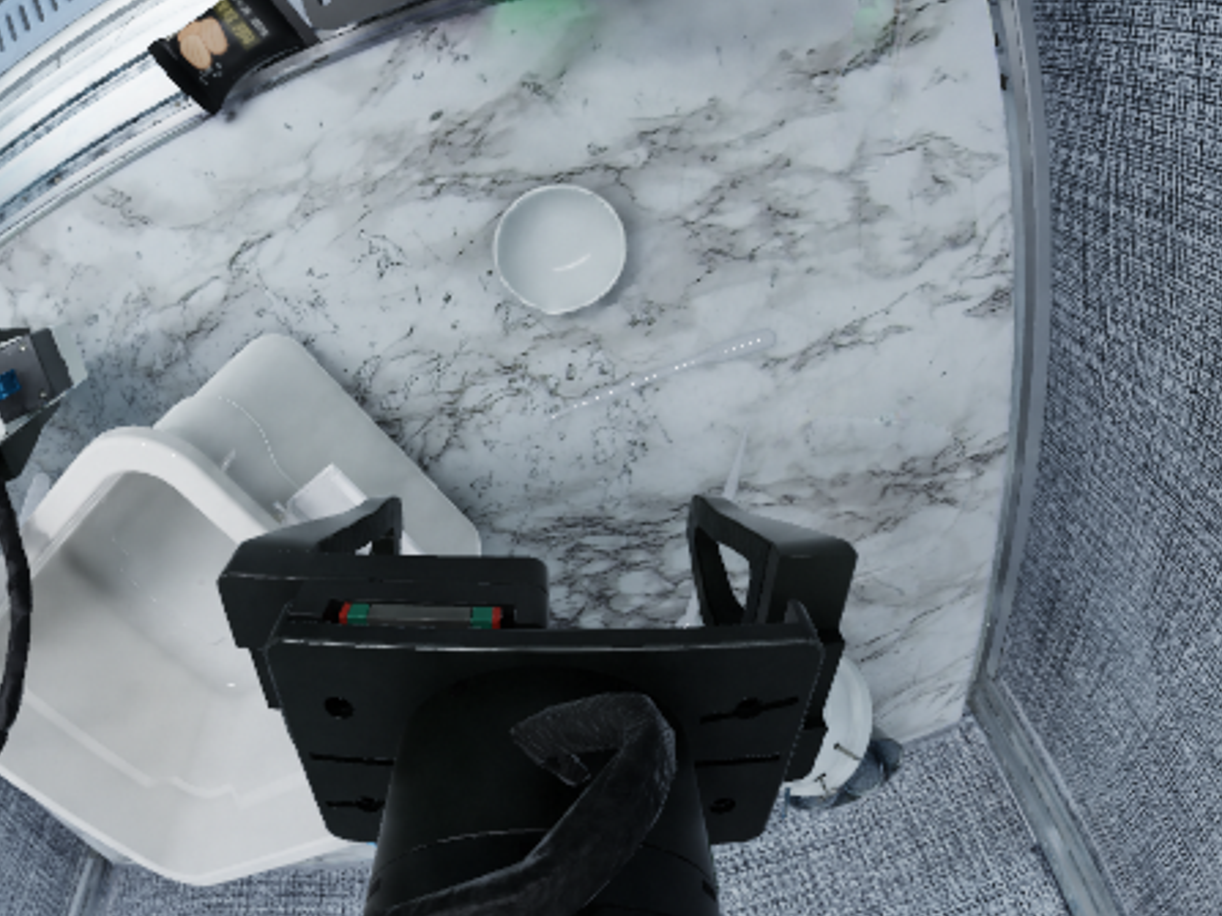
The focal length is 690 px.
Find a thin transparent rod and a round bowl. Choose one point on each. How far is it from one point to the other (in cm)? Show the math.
Thin transparent rod: pixel (761, 343), depth: about 36.4 cm
Round bowl: pixel (556, 269), depth: about 34.7 cm
Offset across the image: about 11.8 cm
Depth offset = 36.4 - 34.7 = 1.7 cm
Total distance = sqrt(offset across the image^2 + depth offset^2) = sqrt(11.8^2 + 1.7^2) = 11.9 cm
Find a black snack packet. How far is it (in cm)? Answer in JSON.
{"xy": [206, 39], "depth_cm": 25.3}
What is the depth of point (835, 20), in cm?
28.6
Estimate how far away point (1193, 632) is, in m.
0.31
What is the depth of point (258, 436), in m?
0.27
